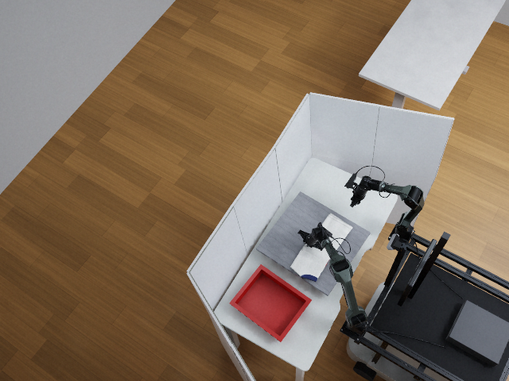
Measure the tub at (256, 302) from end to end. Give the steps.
Physical size ≈ 34.5 cm
Endpoints: (245, 283), (296, 321)
Size in the image = √((296 − 245)² + (321 − 283)²) = 64 px
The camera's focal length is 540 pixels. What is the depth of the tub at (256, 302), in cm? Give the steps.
Distance from the camera = focal length × physical size ÷ size in the image = 540 × 34.5 ÷ 64 = 291.1 cm
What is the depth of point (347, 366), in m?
3.519
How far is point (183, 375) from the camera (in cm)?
355.0
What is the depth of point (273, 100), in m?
4.631
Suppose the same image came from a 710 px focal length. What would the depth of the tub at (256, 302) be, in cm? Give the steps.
Distance from the camera = focal length × physical size ÷ size in the image = 710 × 34.5 ÷ 64 = 382.7 cm
